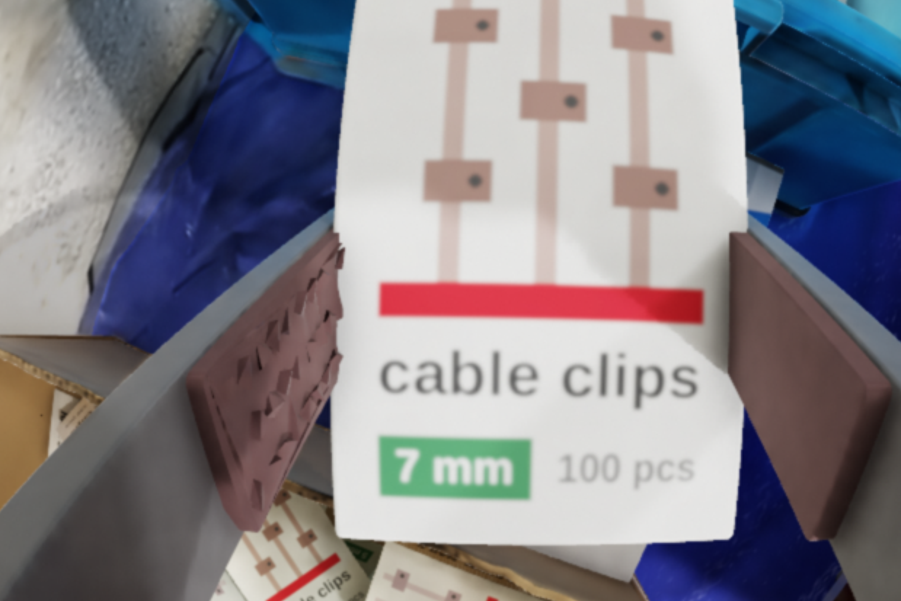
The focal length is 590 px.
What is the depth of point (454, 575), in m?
0.26
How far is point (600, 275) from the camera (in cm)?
8.2
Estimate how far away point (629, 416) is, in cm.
8.4
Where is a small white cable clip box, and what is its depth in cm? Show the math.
Pixel: (495, 127)
Opposite edges: (345, 251), (729, 257)
Apparent size = √((729 - 345)² + (257 - 251)²) = 384 px
Real size ≈ 5.6 cm
Depth = focal length · real size / apparent size = 590 · 5.6 / 384 = 8.6 cm
